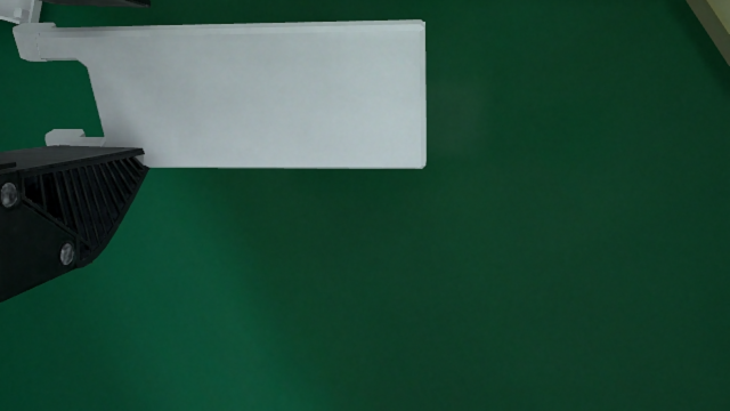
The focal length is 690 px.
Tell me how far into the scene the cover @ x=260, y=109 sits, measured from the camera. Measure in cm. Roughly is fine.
18
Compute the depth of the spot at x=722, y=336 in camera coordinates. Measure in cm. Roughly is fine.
22
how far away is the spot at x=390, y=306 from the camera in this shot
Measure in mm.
254
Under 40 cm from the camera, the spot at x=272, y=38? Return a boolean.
True
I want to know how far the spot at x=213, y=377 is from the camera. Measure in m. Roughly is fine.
0.28
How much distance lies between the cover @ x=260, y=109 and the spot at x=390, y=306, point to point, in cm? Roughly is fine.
11
